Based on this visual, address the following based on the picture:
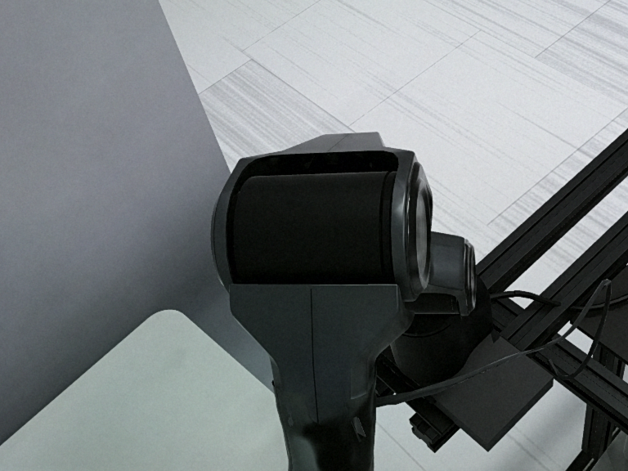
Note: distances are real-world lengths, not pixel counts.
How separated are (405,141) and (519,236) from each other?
1.221m

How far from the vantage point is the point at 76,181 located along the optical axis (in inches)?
29.06

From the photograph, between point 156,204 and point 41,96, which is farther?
point 156,204

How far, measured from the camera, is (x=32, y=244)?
2.425 ft

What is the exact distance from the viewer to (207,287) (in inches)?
37.34

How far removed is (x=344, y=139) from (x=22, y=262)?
431 millimetres

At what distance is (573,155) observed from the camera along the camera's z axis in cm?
188.4

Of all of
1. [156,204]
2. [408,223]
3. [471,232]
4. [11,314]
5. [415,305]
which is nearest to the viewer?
[408,223]

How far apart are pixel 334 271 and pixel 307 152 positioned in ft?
0.230

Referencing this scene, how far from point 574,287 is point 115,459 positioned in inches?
19.05

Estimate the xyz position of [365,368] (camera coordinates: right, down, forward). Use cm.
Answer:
(2.3, 6.0, 36.3)

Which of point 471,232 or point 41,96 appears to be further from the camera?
point 471,232

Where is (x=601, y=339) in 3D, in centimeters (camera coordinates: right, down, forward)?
(28.0, 10.2, 76.8)

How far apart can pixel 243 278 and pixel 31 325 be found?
1.581 feet

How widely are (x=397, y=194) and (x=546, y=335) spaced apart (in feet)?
1.577

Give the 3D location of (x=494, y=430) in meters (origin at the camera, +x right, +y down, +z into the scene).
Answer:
(0.156, 0.169, 0.686)

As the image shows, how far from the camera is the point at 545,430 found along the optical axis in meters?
1.486

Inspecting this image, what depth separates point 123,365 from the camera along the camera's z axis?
2.840 feet

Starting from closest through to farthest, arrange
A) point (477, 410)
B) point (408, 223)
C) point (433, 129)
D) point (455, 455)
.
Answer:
point (408, 223) < point (477, 410) < point (455, 455) < point (433, 129)

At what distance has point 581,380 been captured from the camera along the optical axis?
75.1 cm

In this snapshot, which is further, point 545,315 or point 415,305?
point 545,315

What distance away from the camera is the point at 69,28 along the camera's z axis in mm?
657

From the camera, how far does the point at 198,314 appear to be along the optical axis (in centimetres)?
96.2
